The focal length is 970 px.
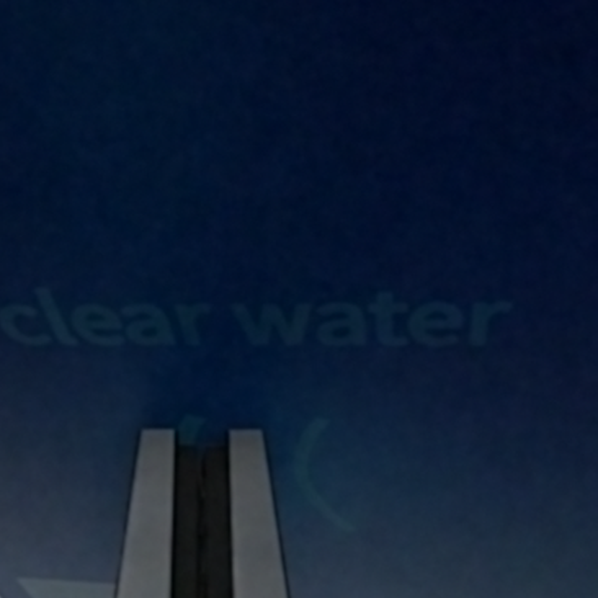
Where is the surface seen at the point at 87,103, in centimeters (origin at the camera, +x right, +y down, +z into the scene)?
(-1.4, -1.3, 6.5)

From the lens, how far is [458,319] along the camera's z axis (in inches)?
3.29

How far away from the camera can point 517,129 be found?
66mm

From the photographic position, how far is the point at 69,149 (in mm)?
69

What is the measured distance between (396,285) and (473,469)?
0.03 m

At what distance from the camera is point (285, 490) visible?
0.11 m

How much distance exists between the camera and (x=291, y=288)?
8.1 cm

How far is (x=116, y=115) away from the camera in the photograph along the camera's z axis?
6.6cm

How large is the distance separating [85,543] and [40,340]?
0.164 ft

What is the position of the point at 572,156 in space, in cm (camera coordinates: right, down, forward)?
(1.8, -1.0, 6.8)

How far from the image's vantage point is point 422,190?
7.1cm

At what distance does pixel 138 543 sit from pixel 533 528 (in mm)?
50

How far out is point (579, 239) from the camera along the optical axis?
0.07 m

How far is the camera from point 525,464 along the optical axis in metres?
0.10

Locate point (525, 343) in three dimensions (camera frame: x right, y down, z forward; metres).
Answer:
(0.019, 0.004, 0.086)

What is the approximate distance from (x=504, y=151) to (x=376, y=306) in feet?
0.06
